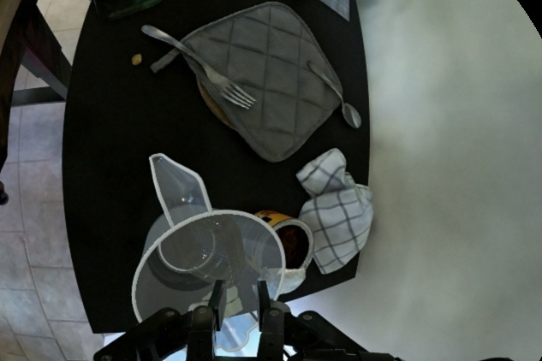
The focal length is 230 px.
<question>What two moves in the plane perpendicular to the gripper's axis would put the TCP in line with the grey pot holder at <267, 37> (mm)?</question>
<answer>right: 32 mm; up: 272 mm</answer>
<question>Is the white checked cloth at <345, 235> to your left, gripper-wise?</question>
<answer>nope</answer>
<question>Gripper needs to go left or right to reach the silver fork?</question>
<answer>left</answer>
<question>Which way must you shift to be aligned with point <146, 207>: left or right?</question>
<answer>left</answer>
<question>What's the remaining forward stroke to the grey pot holder at <267, 37> (mm)?</question>
<answer>146 mm</answer>
<question>What lateral offset separates point <312, 83> from the gripper's fingertips (mm)?</question>
<answer>right: 100 mm</answer>
<question>fingertips to point <124, 271> under 230 mm?</question>
<answer>yep</answer>
<question>wrist cam says up or down from the gripper's centerline for the silver fork?</question>
<answer>up</answer>
